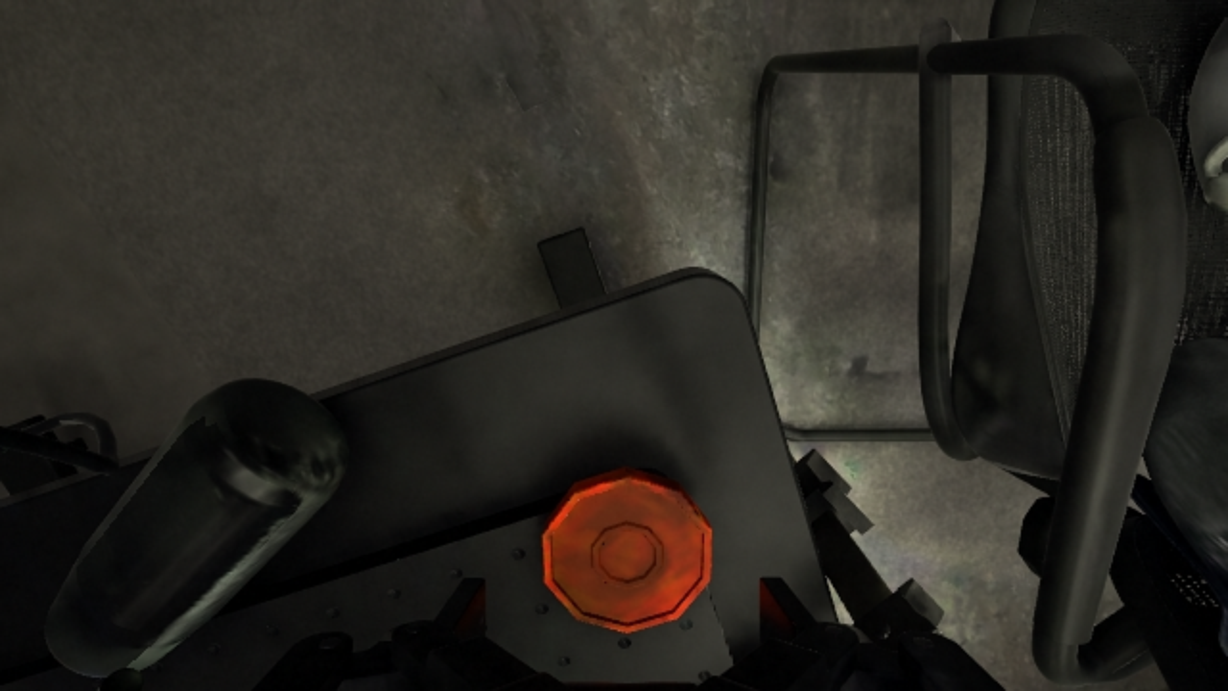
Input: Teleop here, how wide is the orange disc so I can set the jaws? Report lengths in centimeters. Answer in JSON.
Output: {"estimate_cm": 6}
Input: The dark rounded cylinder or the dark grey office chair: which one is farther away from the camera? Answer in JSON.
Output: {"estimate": "dark grey office chair"}
